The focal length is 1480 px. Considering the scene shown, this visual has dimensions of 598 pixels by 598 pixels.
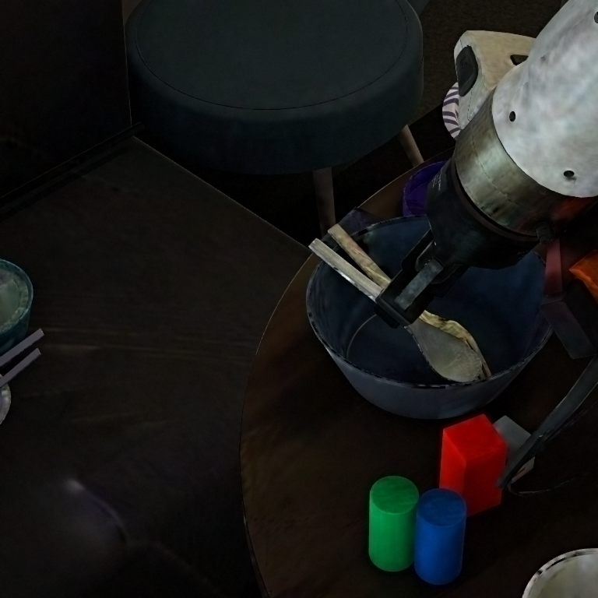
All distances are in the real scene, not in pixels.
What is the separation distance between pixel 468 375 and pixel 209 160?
1.424m

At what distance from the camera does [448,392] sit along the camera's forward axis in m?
0.961

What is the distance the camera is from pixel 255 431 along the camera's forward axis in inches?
39.93

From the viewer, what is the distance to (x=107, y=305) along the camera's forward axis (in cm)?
207.4

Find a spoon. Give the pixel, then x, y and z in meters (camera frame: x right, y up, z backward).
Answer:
(444, 356), at (0.100, -0.040, -1.020)

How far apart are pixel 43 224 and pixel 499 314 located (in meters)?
1.251

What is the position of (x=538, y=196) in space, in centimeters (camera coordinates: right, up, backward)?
(13.2, 5.6, -81.5)

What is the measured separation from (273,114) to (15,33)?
43.9 centimetres

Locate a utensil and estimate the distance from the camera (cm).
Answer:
[350, 249], 105.4 cm

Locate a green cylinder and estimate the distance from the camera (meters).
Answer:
[389,516], 0.888 meters

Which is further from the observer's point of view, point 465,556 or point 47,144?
point 47,144

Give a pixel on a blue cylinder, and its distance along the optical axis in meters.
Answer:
(442, 535), 0.883 meters

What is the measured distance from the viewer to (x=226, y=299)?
2.079 meters

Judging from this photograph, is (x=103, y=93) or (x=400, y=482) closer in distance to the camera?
(x=400, y=482)

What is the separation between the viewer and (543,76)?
0.768 meters

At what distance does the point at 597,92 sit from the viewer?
74.4cm

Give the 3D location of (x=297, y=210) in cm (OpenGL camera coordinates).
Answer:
(-0.4, 17.0, -283.7)

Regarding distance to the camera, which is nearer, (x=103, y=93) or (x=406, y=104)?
(x=103, y=93)

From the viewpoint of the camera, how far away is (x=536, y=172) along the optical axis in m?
0.802

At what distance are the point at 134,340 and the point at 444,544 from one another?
117.9cm

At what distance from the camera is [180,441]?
1.890 meters
